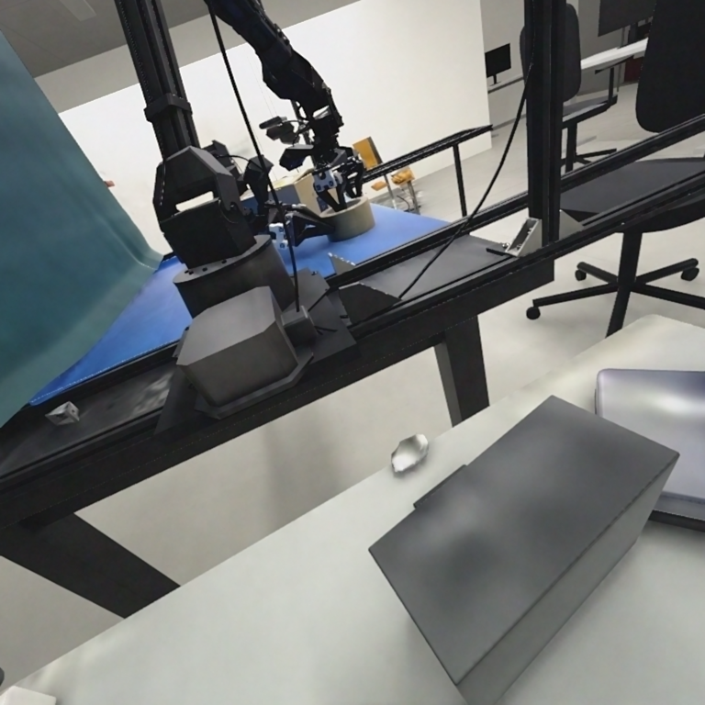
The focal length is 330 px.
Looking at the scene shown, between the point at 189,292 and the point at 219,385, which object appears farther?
the point at 189,292

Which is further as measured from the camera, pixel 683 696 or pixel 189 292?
pixel 189 292

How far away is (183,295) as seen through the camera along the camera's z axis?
0.365m

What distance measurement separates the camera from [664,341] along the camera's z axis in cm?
24.2

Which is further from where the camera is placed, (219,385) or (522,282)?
(522,282)

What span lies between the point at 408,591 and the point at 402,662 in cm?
7.6

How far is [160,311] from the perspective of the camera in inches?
27.35

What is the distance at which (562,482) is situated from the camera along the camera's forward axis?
4.56 inches

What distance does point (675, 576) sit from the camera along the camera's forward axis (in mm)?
141

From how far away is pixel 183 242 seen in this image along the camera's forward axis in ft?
1.217

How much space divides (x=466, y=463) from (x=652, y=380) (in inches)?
4.64

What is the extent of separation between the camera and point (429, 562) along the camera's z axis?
109 millimetres

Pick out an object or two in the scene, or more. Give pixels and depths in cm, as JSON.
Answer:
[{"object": "dark box", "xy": [481, 575], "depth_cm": 10.2}, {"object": "corner bracket", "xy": [70, 410], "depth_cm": 40.5}]

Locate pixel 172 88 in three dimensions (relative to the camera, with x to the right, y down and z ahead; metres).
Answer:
(-0.176, -0.257, 0.320)

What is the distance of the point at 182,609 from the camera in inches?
7.82

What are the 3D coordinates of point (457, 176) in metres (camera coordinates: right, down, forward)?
(0.483, -0.808, 1.511)

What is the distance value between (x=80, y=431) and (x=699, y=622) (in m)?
0.520

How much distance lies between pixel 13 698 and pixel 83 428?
0.283 metres
